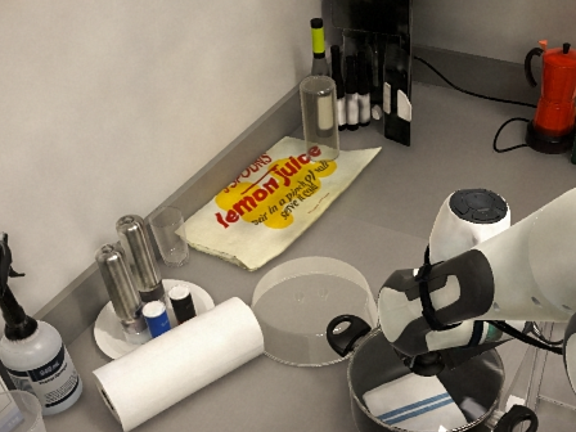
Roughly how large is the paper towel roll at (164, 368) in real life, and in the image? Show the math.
True span ≈ 28.6 cm
Opposite edges: (106, 403), (255, 316)
Span in pixels = √((255 - 106)² + (403 - 316)²) = 173 px
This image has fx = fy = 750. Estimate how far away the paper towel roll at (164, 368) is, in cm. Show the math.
Depth = focal length · true span / span in pixels = 750 · 28.6 / 173 = 124.0 cm
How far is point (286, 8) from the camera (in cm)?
176.4
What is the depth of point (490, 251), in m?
0.670
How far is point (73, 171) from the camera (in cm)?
131.8
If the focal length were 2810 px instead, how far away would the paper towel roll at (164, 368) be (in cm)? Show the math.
Depth = focal length · true span / span in pixels = 2810 · 28.6 / 173 = 464.5 cm
